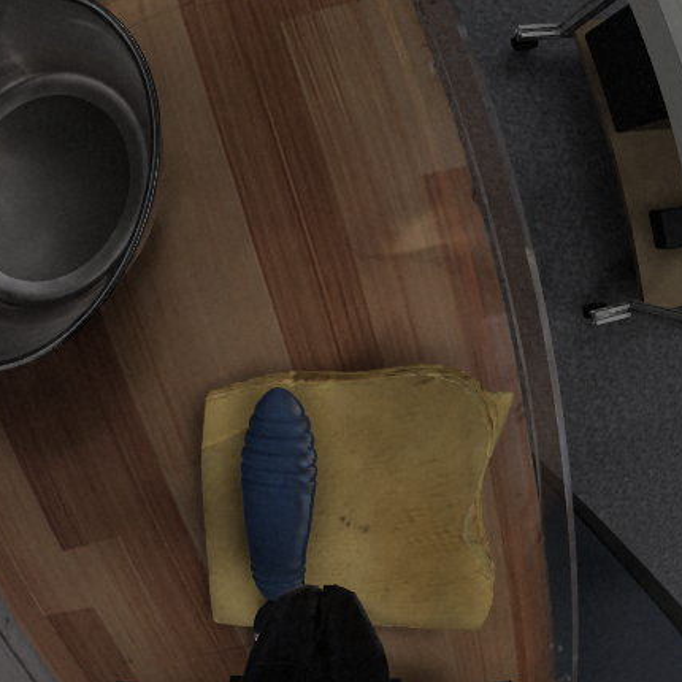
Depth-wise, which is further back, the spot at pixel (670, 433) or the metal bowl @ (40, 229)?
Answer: spot at pixel (670, 433)
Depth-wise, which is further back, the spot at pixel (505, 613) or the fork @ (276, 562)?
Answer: spot at pixel (505, 613)
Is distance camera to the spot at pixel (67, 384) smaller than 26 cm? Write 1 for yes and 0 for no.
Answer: 1
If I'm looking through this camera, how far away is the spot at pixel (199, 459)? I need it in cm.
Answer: 18.8
